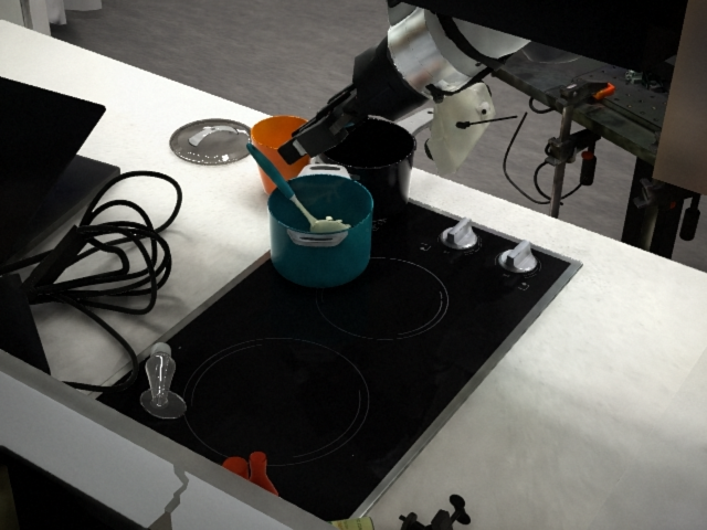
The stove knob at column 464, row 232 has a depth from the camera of 4 ft.
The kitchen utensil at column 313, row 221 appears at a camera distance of 4 ft.
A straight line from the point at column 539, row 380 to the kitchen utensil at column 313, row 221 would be 1 ft long.
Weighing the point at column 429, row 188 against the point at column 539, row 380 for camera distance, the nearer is the point at column 539, row 380.
